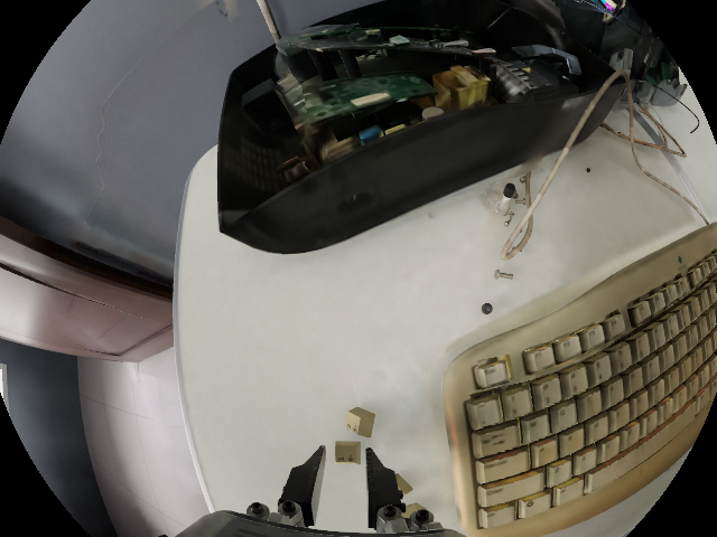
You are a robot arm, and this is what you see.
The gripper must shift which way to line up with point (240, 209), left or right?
left

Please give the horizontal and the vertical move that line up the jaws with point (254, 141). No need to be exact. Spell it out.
nine centimetres left, twenty-four centimetres up

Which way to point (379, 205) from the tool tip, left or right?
right

